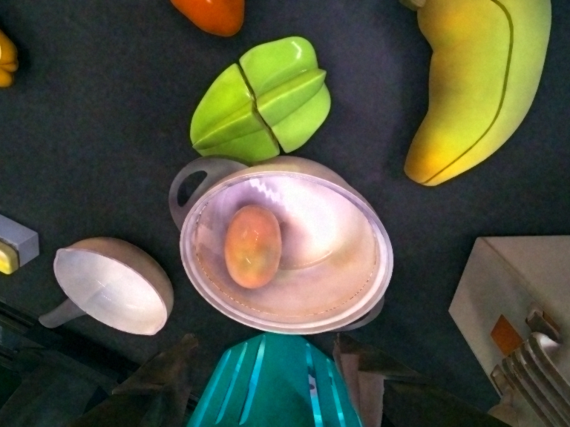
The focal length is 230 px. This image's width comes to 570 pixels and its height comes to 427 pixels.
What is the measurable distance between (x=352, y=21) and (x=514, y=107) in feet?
0.26

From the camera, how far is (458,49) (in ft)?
0.34

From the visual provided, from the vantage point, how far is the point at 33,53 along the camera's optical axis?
12.7 cm

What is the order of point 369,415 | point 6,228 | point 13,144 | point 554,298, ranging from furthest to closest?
point 6,228 → point 13,144 → point 554,298 → point 369,415

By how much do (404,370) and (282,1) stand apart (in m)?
0.16

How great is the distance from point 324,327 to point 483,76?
14.6cm

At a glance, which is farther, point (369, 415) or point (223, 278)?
point (223, 278)

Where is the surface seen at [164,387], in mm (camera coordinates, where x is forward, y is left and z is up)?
(56, 32, -45)

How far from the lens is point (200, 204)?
0.11 m

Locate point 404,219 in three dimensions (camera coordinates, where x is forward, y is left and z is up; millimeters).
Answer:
(177, -78, -4)

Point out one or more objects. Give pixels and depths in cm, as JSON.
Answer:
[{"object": "toy star fruit", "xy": [283, 66], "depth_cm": 10.5}, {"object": "toy egg", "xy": [254, 226], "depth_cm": 14.3}, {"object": "toy frying pan", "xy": [96, 286], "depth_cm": 22.5}, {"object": "yellow banana", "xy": [473, 110], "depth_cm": 11.2}]

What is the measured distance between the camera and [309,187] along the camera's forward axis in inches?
6.47

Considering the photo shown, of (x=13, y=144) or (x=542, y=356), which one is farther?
(x=13, y=144)

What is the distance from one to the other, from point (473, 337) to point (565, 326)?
69mm

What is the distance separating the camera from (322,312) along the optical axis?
0.536 ft

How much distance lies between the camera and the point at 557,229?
0.577ft

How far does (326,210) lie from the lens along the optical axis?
173 millimetres

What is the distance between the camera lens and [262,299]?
178mm
